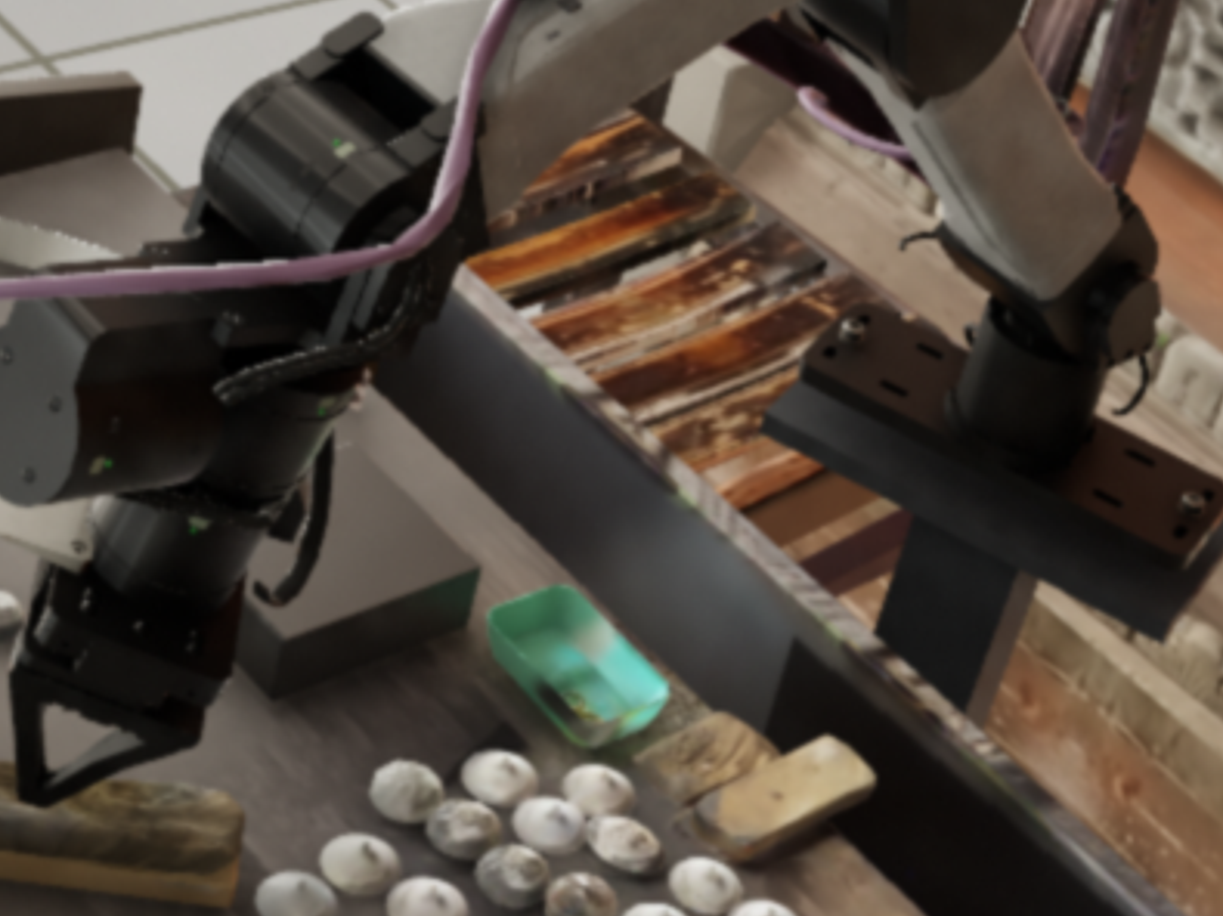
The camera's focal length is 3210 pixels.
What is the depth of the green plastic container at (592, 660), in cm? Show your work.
Physical size ~ 7.8 cm
Edges: (509, 600), (639, 729)
Size in the image = sqrt((639 - 509)**2 + (729 - 600)**2) = 183 px
Distance = focal length * physical size / size in the image = 3210 * 7.8 / 183 = 136.8 cm
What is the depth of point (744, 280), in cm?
229.4
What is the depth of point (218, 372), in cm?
100.6
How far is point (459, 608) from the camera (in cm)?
131.2
